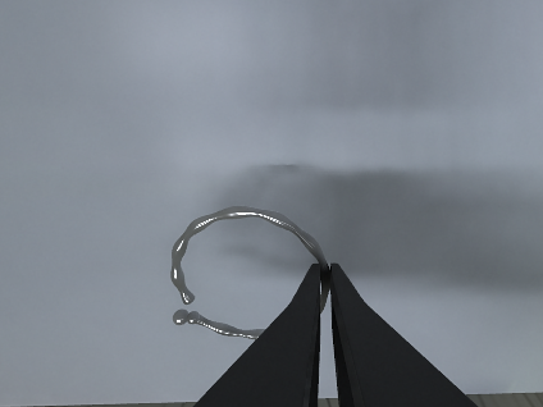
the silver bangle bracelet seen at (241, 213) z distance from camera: 3.9 inches.
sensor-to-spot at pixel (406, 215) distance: 5.9 inches.
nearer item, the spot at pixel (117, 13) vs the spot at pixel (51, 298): The spot at pixel (117, 13).
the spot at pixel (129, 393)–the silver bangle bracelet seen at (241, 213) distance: 10.2 inches.
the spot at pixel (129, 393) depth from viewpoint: 10.6 inches.
